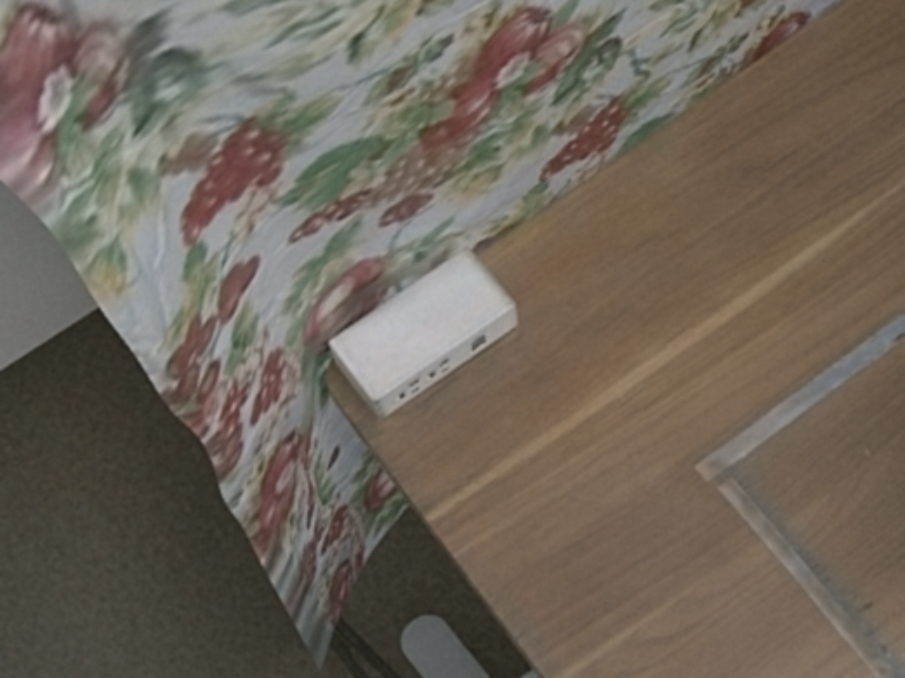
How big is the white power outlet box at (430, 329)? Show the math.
True size ≈ 14.8 cm
Endpoints: (351, 384), (498, 282)
Size in the image = √((498 - 351)² + (384 - 282)²) = 179 px
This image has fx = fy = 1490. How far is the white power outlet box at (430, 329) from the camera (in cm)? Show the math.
Distance from the camera = focal length · true size / size in the image = 1490 · 14.8 / 179 = 123.2 cm
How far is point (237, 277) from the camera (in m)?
1.012
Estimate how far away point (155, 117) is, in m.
0.816
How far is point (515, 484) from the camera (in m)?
1.228
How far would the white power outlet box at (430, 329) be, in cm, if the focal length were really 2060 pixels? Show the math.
Distance from the camera = focal length · true size / size in the image = 2060 · 14.8 / 179 = 170.3 cm
